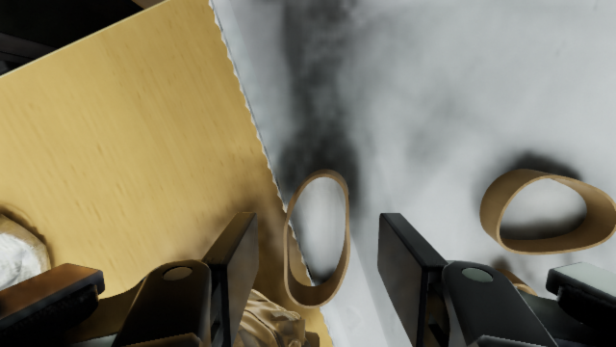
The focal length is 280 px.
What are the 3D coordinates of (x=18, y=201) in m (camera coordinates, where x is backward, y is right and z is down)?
(-0.279, -0.285, 0.028)

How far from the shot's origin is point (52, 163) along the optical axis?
27.2 cm

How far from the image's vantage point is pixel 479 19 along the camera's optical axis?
10.7 cm

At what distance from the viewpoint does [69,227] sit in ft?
0.934

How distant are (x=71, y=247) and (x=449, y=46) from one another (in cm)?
36.7

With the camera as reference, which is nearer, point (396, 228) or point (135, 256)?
point (396, 228)

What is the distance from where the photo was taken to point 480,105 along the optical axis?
0.370 ft

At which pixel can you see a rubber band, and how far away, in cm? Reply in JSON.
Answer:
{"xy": [492, 209], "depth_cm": 11.4}

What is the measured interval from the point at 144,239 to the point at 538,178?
31.7 cm

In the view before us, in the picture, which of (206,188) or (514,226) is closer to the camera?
(514,226)

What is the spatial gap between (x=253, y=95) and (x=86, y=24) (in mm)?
470

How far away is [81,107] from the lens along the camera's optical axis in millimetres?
262

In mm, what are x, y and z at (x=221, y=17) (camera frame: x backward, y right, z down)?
(-101, -31, -55)

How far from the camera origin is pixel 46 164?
272 millimetres

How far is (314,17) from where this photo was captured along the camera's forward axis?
0.100m

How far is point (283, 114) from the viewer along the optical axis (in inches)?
4.18

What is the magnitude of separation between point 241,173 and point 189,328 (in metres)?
0.241
